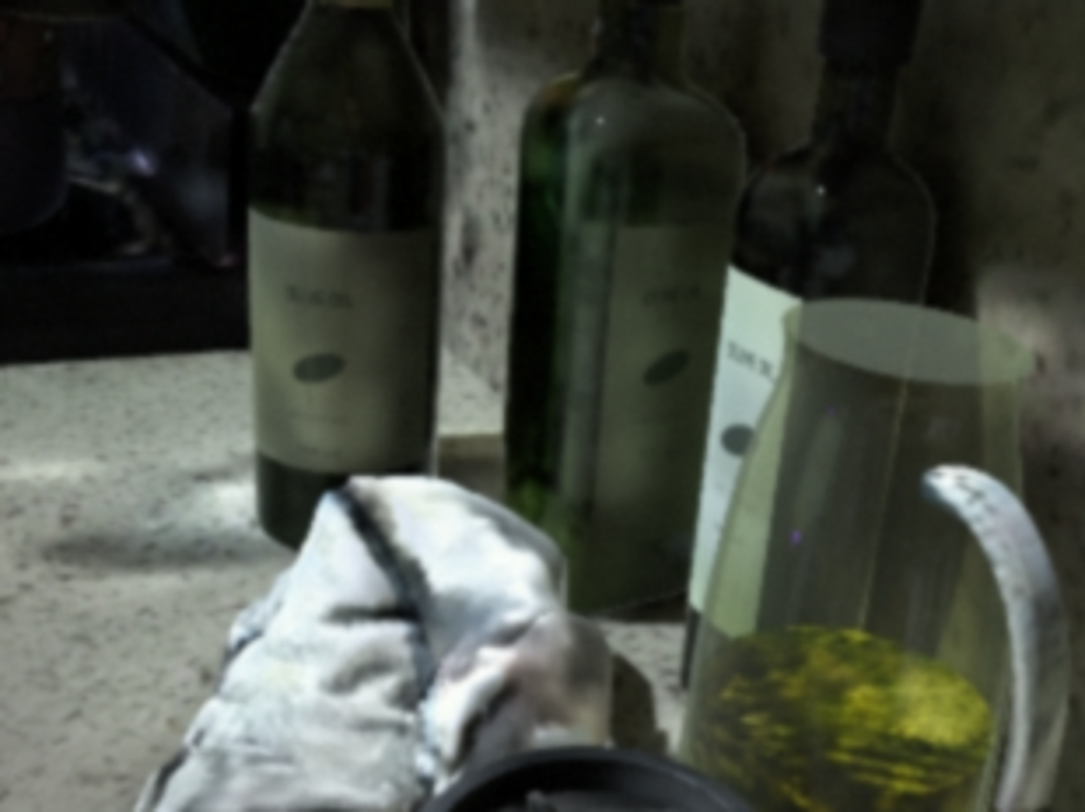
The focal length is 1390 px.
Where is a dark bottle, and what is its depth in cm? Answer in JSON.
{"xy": [348, 169], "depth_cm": 53.6}
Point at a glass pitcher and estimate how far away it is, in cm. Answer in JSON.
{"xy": [929, 551], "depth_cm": 38.3}
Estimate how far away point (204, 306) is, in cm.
80.6
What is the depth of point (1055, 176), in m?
0.428
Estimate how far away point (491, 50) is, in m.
0.763
